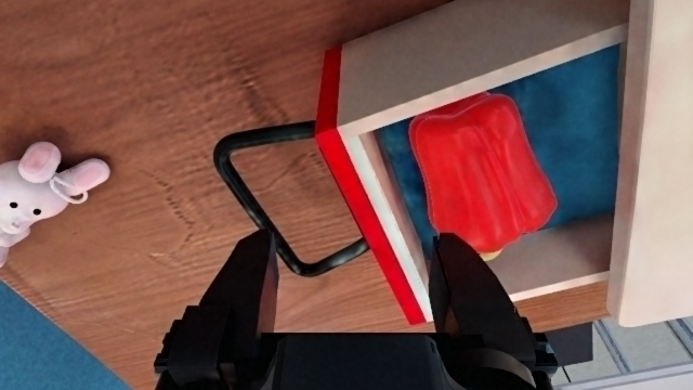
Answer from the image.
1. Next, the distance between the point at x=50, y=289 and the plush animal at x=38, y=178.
The straight-line distance between the point at x=50, y=289 and the plush animal at x=38, y=178 is 13.1 centimeters.
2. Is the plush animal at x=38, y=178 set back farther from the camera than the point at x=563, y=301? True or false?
False
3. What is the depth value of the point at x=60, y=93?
The camera sees the point at x=60, y=93 at a depth of 22.8 centimeters.
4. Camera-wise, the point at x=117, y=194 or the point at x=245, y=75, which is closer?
Measured from the camera, the closer of the point at x=117, y=194 and the point at x=245, y=75 is the point at x=245, y=75.
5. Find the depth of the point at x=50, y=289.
Measured from the camera, the point at x=50, y=289 is 31.9 centimeters away.
